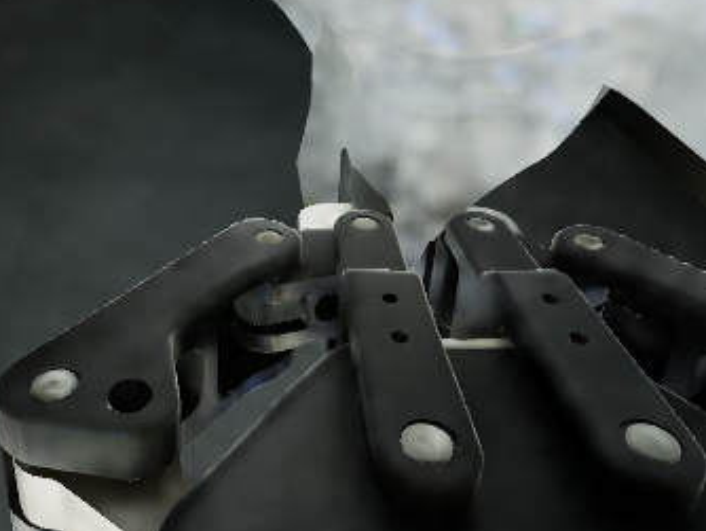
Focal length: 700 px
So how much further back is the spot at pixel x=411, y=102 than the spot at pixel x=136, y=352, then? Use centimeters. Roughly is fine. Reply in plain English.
Along the optical axis, the spot at pixel x=411, y=102 is offset behind the spot at pixel x=136, y=352 by 3 centimetres.
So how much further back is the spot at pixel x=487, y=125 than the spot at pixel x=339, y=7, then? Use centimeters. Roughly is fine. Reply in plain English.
Along the optical axis, the spot at pixel x=487, y=125 is offset behind the spot at pixel x=339, y=7 by 2 centimetres.
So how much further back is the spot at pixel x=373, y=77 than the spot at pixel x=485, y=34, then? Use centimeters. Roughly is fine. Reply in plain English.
Along the optical axis, the spot at pixel x=373, y=77 is offset behind the spot at pixel x=485, y=34 by 2 centimetres.
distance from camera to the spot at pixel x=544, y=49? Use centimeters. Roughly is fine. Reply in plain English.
The camera depth at the spot at pixel x=544, y=49 is 12 centimetres.
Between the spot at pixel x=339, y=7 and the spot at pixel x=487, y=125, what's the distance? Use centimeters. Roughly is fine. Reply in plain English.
The distance of the spot at pixel x=339, y=7 from the spot at pixel x=487, y=125 is about 4 centimetres.
